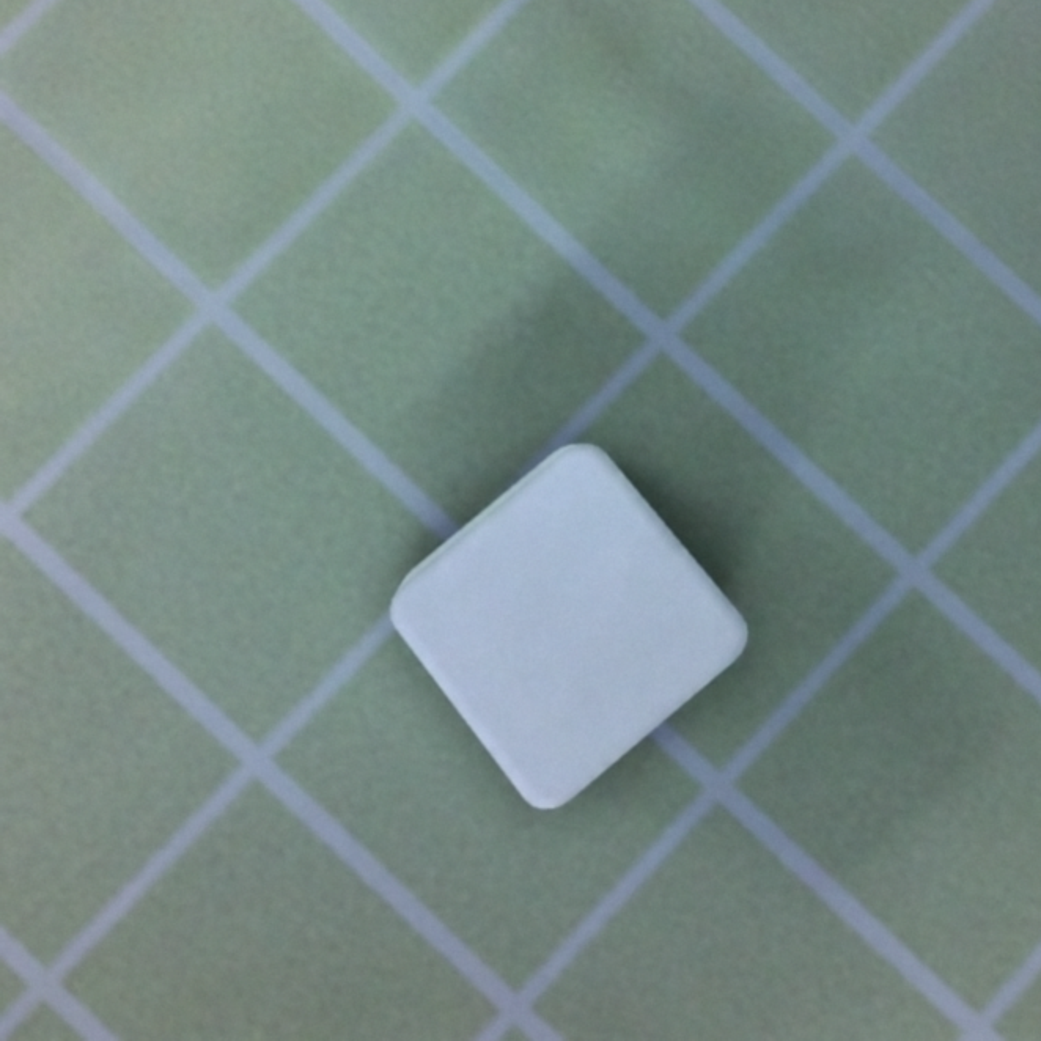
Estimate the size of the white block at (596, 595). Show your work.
True size: about 3.3 cm
Opposite edges: (459, 711), (672, 533)
Apparent size = sqrt((672 - 459)^2 + (711 - 533)^2) = 278 px
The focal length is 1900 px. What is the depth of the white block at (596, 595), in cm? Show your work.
Depth = focal length * true size / apparent size = 1900 * 3.3 / 278 = 22.6 cm
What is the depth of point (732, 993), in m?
0.252
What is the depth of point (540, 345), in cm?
26.1
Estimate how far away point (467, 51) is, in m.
0.264
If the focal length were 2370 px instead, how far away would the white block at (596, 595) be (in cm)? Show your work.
Depth = focal length * true size / apparent size = 2370 * 3.3 / 278 = 28.1 cm
